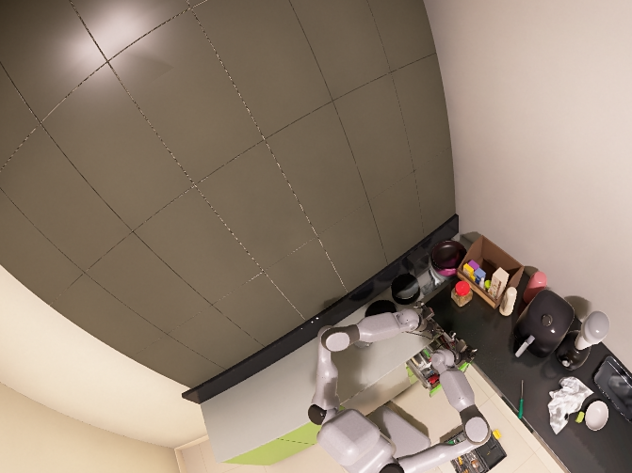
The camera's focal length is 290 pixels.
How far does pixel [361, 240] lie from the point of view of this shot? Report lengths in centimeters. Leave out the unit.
150.9

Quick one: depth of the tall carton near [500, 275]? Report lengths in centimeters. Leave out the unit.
122.1

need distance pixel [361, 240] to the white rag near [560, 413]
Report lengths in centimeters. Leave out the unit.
138.5

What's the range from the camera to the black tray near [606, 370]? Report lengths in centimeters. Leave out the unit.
83.2

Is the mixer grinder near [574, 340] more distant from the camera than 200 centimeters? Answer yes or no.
No

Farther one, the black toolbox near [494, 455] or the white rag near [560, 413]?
black toolbox

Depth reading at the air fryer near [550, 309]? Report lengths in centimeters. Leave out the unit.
98.3

